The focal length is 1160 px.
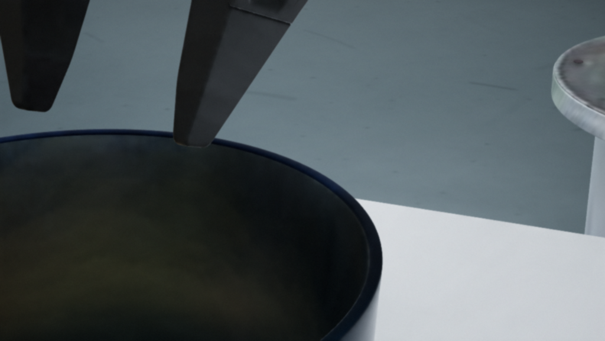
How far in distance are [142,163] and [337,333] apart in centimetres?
13.8

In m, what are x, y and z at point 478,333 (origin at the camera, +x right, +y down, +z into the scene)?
(0.065, 0.060, 0.428)

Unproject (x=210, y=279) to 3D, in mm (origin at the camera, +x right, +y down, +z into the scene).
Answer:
(-31, 37, 390)

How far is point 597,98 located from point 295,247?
382mm

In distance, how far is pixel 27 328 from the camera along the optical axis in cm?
39.6

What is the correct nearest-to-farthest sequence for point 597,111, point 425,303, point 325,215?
point 325,215
point 425,303
point 597,111

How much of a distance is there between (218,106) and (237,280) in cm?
12.6

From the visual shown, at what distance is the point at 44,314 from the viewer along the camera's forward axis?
15.64 inches

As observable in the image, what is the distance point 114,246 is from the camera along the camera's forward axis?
0.394 meters

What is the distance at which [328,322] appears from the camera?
0.352 metres

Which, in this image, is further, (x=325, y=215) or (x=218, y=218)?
(x=218, y=218)

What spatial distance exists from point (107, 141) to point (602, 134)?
37.9cm

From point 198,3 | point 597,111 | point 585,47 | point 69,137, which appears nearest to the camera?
point 198,3

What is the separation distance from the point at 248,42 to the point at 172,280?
5.86 inches

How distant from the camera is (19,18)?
284 millimetres

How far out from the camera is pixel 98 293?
39.9 centimetres

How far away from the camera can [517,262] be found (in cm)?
47.8

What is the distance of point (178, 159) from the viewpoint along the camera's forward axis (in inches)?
14.96

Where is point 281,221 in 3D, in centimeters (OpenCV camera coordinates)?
(-0.7, 1.6, 36.5)

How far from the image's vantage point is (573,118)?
69.9 cm

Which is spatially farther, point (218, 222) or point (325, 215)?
point (218, 222)

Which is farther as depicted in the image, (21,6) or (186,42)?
(21,6)
